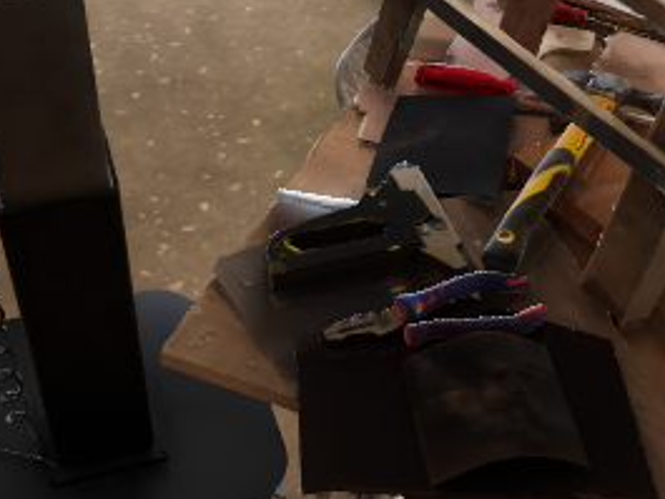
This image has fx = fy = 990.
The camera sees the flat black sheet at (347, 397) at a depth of 0.726 metres.
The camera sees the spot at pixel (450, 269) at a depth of 0.794 metres.
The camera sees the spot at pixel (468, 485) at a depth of 0.679 metres.
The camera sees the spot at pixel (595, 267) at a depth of 0.784 metres.
